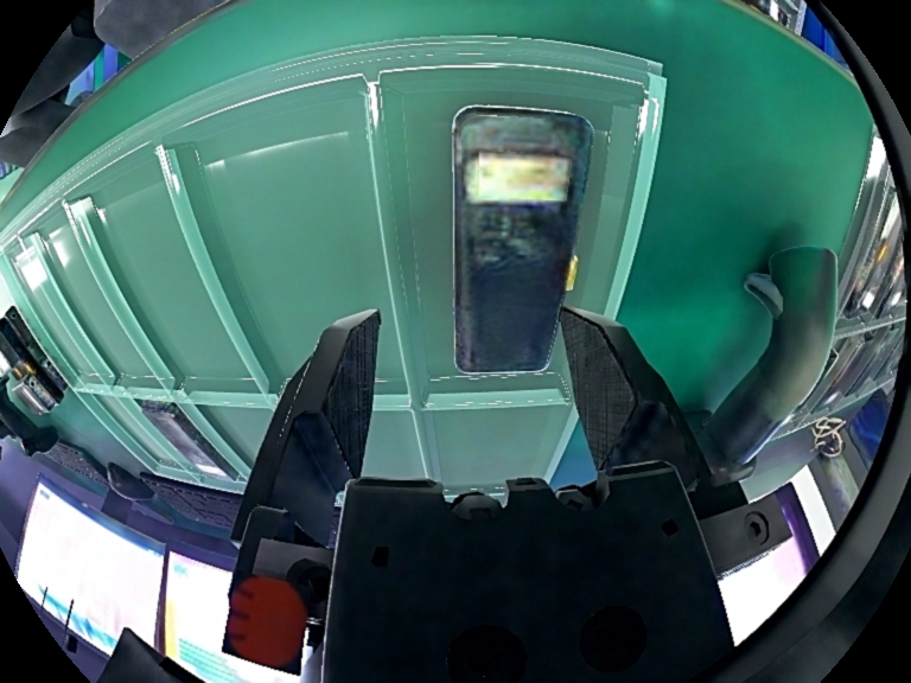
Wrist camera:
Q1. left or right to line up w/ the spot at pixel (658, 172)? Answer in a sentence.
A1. From the hand's current position, the spot at pixel (658, 172) is to the right.

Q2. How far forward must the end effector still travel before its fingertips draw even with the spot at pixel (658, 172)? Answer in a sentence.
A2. The approach depth from the fingertips to the spot at pixel (658, 172) is about 3.7 cm.

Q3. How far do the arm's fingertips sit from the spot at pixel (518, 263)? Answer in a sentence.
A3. From the fingertips, the distance to the spot at pixel (518, 263) comes to 2.9 cm.

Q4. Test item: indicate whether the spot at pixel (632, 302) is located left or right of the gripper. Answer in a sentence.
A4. Relative to the end effector, the spot at pixel (632, 302) falls on the right.

